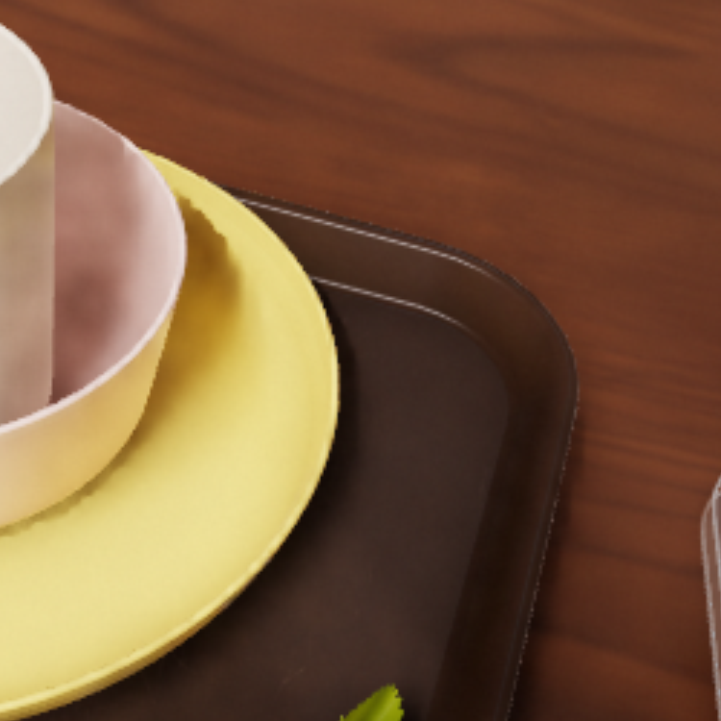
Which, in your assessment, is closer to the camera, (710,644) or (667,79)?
(710,644)

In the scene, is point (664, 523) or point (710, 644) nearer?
point (710, 644)

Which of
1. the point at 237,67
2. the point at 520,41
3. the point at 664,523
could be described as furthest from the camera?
the point at 520,41

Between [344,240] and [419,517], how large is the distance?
0.090 m

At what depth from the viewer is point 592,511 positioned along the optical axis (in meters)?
0.308

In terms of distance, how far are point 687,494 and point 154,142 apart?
19.9 centimetres

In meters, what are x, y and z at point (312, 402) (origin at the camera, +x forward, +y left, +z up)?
(0.306, 0.012, -0.011)

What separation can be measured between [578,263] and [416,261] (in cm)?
5.8

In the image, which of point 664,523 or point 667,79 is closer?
point 664,523

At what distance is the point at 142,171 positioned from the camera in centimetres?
30.3

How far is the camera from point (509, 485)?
302mm

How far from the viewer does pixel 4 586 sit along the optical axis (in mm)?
272

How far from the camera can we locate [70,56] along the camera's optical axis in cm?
42.4

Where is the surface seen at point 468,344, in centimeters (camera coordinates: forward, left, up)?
(34.2, -3.0, 0.4)

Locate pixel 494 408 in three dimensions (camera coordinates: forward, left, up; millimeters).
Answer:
(326, -36, -13)

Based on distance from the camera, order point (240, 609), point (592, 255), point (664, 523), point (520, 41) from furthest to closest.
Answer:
point (520, 41) > point (592, 255) > point (664, 523) > point (240, 609)

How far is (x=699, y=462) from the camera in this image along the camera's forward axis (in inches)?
12.71

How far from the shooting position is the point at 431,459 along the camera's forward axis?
31.1 centimetres

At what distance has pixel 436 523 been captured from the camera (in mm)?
297

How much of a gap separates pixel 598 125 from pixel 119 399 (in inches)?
8.93

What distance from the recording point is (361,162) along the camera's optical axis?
400mm

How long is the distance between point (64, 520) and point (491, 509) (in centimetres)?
10.2

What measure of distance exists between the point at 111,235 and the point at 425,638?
0.428 feet
